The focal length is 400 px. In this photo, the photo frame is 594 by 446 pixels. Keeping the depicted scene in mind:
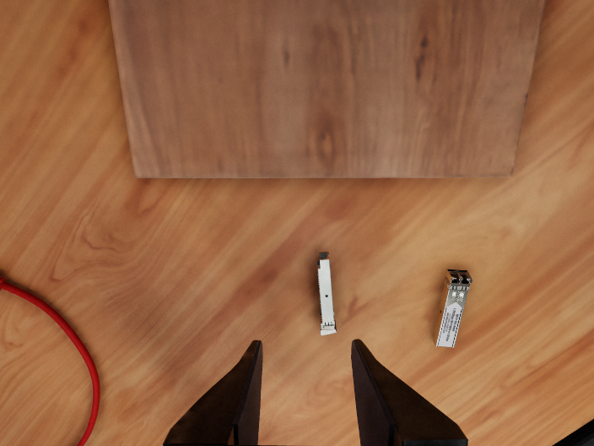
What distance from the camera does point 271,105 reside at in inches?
8.70

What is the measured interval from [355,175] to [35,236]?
217 millimetres

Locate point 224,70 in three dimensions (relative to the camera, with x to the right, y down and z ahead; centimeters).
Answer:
(-3.9, -8.3, 21.5)

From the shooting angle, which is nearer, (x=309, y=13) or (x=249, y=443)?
(x=249, y=443)

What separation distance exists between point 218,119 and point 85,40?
8.9cm

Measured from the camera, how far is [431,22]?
0.206 m

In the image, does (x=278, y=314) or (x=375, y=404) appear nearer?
(x=375, y=404)

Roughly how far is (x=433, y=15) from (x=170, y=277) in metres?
0.225

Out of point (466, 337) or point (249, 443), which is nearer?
point (249, 443)

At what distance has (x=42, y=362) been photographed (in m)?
0.302

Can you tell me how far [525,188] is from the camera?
0.250m

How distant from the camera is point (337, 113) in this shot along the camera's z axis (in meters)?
0.222

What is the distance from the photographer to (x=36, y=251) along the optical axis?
0.885 feet

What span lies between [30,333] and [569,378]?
15.77 inches

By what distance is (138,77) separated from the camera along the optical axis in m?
0.217

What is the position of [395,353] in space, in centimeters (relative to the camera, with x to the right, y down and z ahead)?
(7.2, 9.6, 29.3)

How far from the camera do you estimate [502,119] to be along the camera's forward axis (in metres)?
0.222
